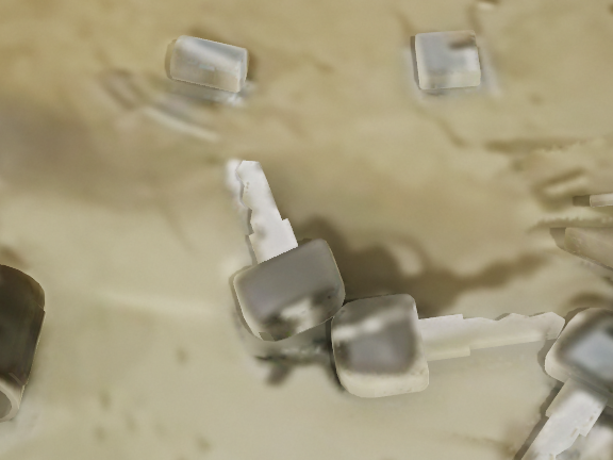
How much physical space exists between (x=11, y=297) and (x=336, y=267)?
5.9 cm

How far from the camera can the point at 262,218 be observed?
0.38 meters

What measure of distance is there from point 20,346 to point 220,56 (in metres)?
0.08

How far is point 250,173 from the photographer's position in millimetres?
384

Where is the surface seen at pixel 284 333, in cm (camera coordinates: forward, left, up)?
(36.0, 0.4, -1.9)

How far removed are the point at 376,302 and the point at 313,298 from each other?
0.01m

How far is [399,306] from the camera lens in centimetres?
36.3

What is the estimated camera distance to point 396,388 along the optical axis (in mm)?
355

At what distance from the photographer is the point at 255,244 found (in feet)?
1.22

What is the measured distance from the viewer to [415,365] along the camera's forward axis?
35.6 centimetres

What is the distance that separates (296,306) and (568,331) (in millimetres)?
49

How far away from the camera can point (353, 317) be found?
0.36m

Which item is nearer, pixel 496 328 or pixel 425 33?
pixel 496 328

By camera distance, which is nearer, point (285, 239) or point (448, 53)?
point (285, 239)

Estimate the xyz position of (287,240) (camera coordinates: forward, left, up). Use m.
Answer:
(0.371, 0.003, -0.002)

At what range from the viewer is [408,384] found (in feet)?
1.16

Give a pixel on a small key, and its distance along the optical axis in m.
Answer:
(305, 301), 0.360 m

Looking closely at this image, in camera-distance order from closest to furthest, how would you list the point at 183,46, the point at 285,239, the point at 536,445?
the point at 536,445, the point at 285,239, the point at 183,46
